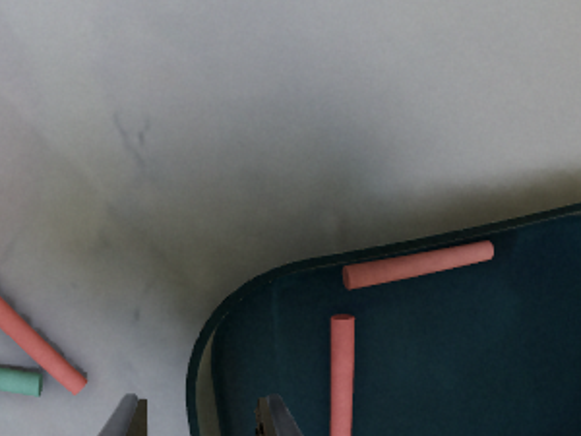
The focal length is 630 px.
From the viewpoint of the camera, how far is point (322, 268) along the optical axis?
0.922 feet

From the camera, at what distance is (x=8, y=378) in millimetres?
252

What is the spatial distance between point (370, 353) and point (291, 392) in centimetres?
4.0

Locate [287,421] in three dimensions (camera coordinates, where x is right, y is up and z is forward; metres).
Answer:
(0.000, -0.048, 0.146)

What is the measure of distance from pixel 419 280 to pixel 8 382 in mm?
191

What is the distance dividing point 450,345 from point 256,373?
0.308 ft

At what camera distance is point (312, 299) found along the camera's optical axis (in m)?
0.283

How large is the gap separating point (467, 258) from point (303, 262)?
105 mm

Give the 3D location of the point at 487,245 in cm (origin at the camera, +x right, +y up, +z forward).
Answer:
(9.3, -1.4, 29.0)

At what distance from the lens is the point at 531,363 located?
0.307m

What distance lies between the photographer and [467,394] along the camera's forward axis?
0.986 feet

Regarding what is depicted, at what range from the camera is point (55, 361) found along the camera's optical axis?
0.842 feet

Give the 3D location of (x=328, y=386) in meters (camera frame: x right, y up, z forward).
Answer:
(0.018, -0.078, 0.286)

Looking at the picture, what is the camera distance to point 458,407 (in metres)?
0.300

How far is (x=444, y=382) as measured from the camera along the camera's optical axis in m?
0.298

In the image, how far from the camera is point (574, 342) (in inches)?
12.29
